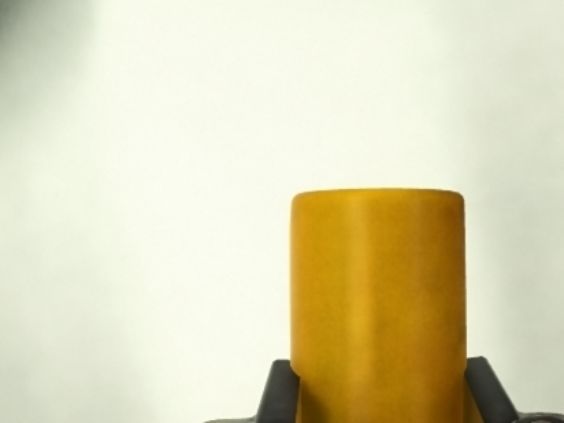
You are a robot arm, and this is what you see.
Q: Say the depth of the surface at (215, 197). Report lengths in centimeters.
A: About 31.6 centimeters.
Q: Guess how far the surface at (193, 368) is from the lens. Report lengths in centimeters.
A: About 31.1 centimeters.
Q: What's the depth to the surface at (501, 48) in centimeters?
A: About 30.7 centimeters.
Q: Estimate the distance between the camera and the surface at (363, 7). Report lengths in centimeters.
A: About 31.6 centimeters.
Q: What distance separates the surface at (492, 299) from the camera in centimeters?
A: About 29.9 centimeters.
